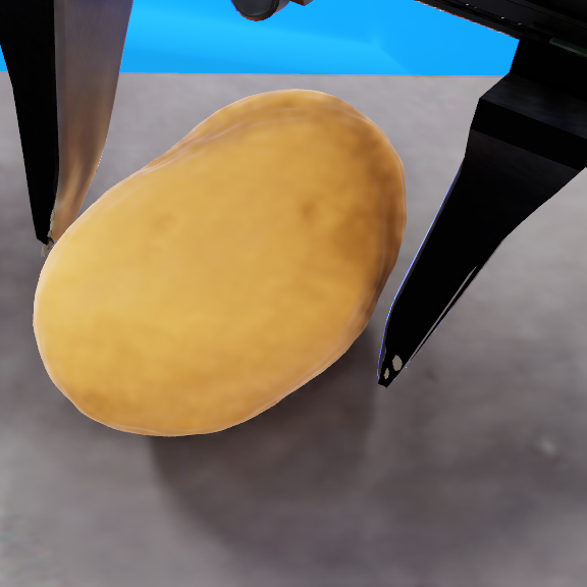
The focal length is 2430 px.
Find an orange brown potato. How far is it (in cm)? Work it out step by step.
Location: (214, 315)
Edges: (62, 392), (395, 149)
Span in pixels = √((395 - 62)² + (392 - 149)²) = 412 px
True span ≈ 8.5 cm
Depth = focal length · true span / span in pixels = 2430 · 8.5 / 412 = 50.1 cm
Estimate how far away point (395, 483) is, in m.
0.500
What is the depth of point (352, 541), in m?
0.492
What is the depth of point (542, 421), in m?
0.508
